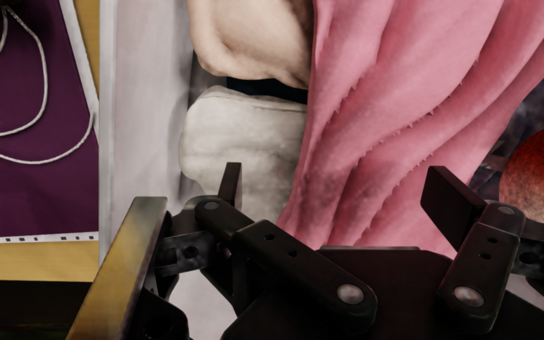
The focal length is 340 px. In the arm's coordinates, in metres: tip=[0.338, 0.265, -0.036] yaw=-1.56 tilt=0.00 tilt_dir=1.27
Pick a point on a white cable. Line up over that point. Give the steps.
White cable: pixel (46, 83)
Spot straight below the gripper: (325, 161)
Error right in the picture: about -0.213 m
Error up in the picture: about 0.015 m
Picture right, in the arm's axes = (cos(yaw), sin(yaw)) = (cos(-1.56), sin(-1.56)) = (0.011, -1.000)
Picture up, in the arm's axes = (-sin(yaw), cos(yaw)) = (1.000, 0.011)
Move = error right * picture right + error up * picture up = -0.213 * (0.011, -1.000) + 0.015 * (1.000, 0.011) = (0.013, 0.213) m
New position = tip + move = (0.338, 0.265) + (0.013, 0.213) = (0.351, 0.478) m
Distance to move = sqrt(0.013^2 + 0.213^2) = 0.213 m
Lined up before moving (within 0.02 m)? 0.213 >= 0.02, so no
